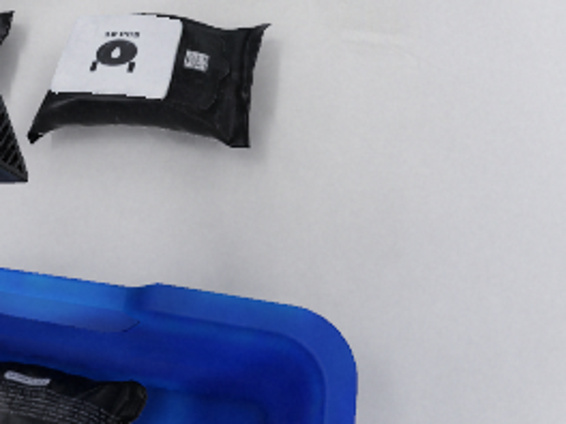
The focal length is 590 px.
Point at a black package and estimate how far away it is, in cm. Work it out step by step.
Pixel: (99, 54)
Edge pixels: (53, 77), (252, 81)
Size in pixels = sqrt((252 - 53)^2 + (81 - 77)^2) = 199 px
Actual size ≈ 10.5 cm
Distance from the camera = focal length * actual size / size in pixels = 590 * 10.5 / 199 = 31.1 cm
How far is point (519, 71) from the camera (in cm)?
32.6
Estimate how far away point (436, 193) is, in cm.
29.8
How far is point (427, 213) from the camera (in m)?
0.29
